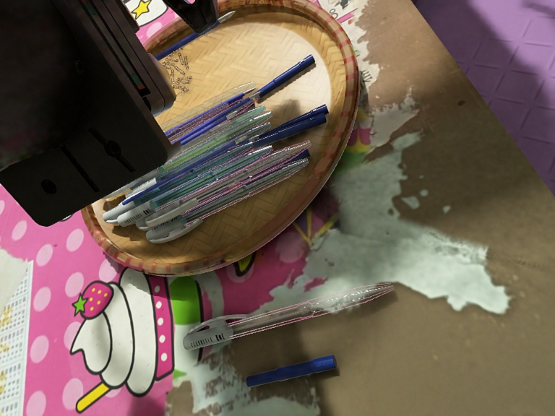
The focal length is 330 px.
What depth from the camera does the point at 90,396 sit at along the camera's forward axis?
0.826 feet

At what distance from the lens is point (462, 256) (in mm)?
188

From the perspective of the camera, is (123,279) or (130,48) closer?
(130,48)

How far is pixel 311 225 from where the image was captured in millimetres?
229

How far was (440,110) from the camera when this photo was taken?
0.726 ft

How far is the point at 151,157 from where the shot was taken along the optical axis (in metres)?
0.110

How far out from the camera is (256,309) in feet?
0.736

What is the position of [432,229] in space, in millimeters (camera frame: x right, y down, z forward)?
(92, 13, 199)

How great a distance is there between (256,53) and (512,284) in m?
0.262

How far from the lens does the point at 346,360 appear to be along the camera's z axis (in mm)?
193

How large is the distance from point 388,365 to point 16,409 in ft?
0.990

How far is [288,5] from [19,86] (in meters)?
0.267

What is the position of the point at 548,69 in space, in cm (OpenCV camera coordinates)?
(39.1, -20.0, 48.1)

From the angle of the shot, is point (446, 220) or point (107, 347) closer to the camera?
point (446, 220)

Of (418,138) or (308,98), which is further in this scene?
(308,98)

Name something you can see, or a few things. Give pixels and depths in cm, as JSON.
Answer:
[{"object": "blue ink cartridge", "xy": [165, 54], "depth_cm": 20.1}, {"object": "white capped clear pen barrel", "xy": [261, 323], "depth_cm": 20.9}]

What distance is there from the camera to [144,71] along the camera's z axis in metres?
0.114

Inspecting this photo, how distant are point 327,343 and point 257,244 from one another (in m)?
0.075
